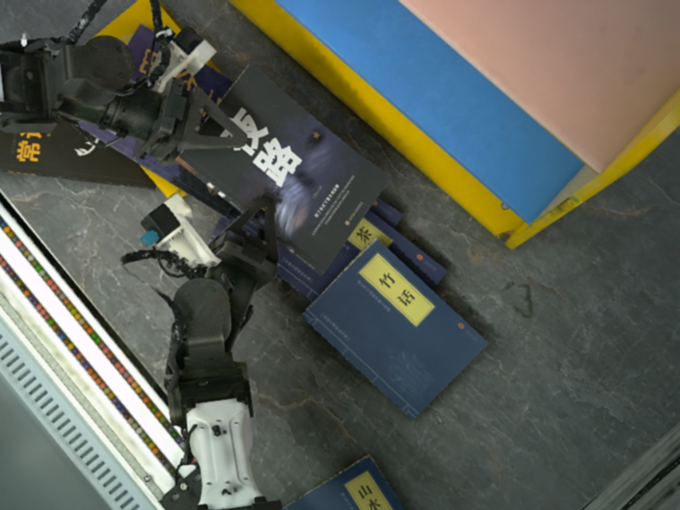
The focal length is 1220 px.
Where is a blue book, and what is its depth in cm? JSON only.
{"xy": [414, 330], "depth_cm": 146.1}
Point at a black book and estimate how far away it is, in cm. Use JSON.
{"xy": [298, 152], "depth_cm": 139.7}
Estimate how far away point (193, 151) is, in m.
1.357
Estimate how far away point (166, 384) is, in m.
1.275
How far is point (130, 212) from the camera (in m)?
1.515
